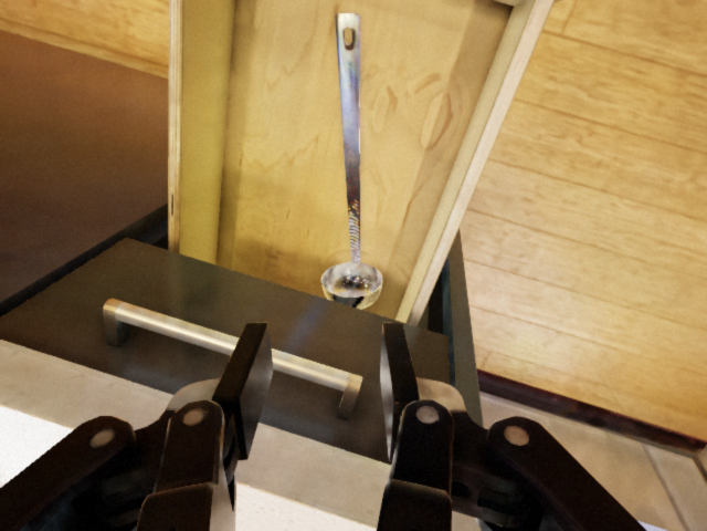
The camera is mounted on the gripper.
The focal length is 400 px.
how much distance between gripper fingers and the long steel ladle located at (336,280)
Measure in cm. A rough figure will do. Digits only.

35

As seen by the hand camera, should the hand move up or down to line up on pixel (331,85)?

up

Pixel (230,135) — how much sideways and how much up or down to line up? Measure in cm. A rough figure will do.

12 left / 3 up

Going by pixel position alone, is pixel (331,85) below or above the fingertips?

above

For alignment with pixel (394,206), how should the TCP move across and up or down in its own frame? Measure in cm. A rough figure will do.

5 right / 4 down

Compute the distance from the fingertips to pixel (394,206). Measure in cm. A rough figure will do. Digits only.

32

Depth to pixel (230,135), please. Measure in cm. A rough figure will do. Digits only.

43

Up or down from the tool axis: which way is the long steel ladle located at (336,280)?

down

